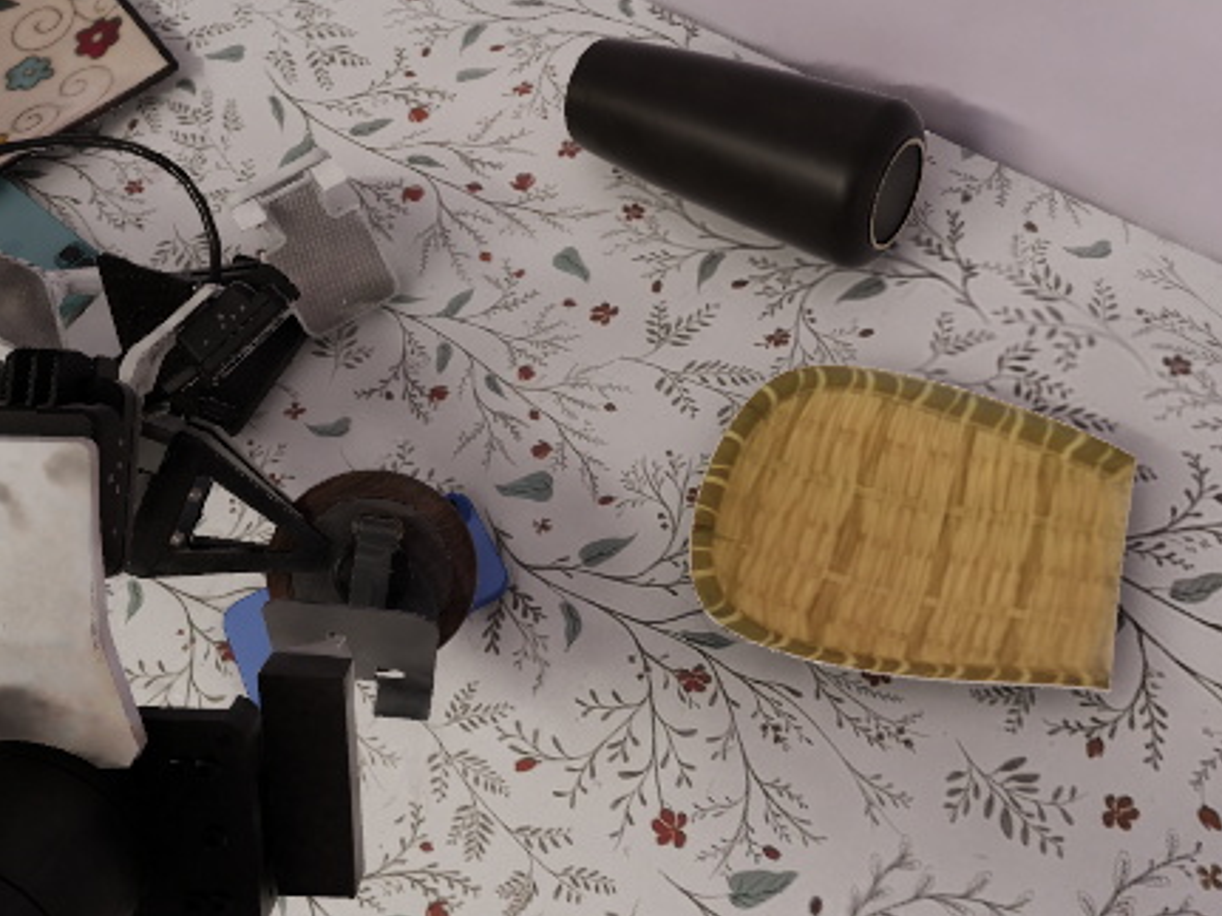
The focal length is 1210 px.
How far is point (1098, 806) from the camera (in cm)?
56.0
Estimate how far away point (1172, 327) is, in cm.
68.2
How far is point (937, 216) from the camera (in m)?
0.740
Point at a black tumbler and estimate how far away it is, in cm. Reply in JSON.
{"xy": [792, 188], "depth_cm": 66.6}
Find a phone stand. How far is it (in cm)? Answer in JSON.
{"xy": [409, 528], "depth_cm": 56.1}
